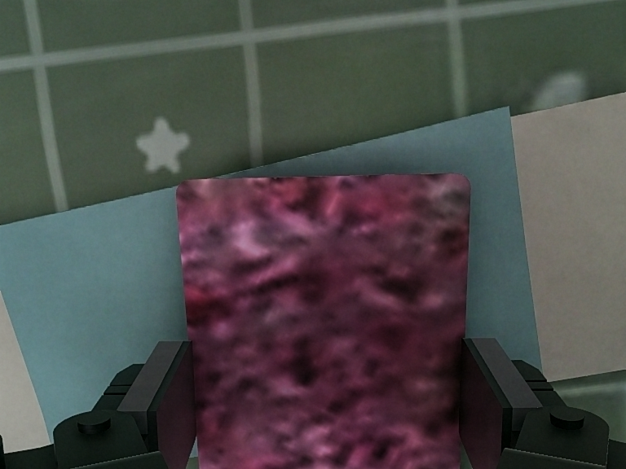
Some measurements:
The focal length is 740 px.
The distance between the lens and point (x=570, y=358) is 18.3 centimeters.
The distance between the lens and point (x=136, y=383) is 13.1 centimeters.
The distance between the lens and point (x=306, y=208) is 14.8 centimeters.
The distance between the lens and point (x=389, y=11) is 16.8 centimeters.
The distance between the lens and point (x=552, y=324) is 18.1 centimeters.
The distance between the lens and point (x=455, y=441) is 15.8 centimeters.
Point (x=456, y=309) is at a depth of 15.2 centimeters.
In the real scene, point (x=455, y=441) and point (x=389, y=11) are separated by 9.6 centimeters, point to point.
